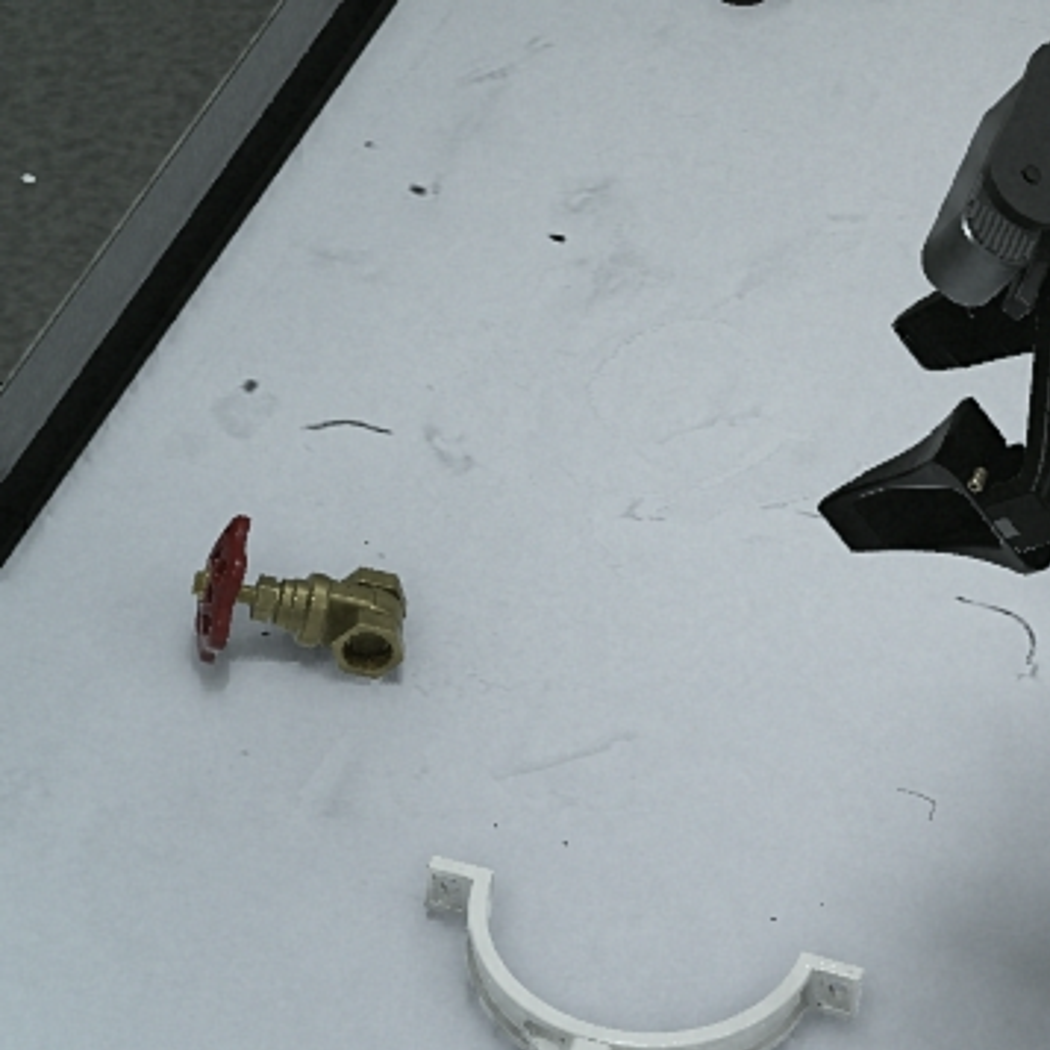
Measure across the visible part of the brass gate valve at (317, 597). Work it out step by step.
True span ≈ 7.4 cm
Opposite edges: (191, 586), (405, 605)
Span in the image = √((405 − 191)² + (605 − 586)²) = 215 px
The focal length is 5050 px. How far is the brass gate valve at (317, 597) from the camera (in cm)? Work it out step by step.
Distance from the camera = focal length × true span ÷ span in the image = 5050 × 7.4 ÷ 215 = 173.8 cm
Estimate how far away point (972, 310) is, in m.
1.590
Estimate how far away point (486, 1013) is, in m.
1.632
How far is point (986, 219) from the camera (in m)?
1.446
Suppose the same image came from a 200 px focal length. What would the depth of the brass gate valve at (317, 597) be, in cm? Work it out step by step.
Distance from the camera = focal length × true span ÷ span in the image = 200 × 7.4 ÷ 215 = 6.9 cm
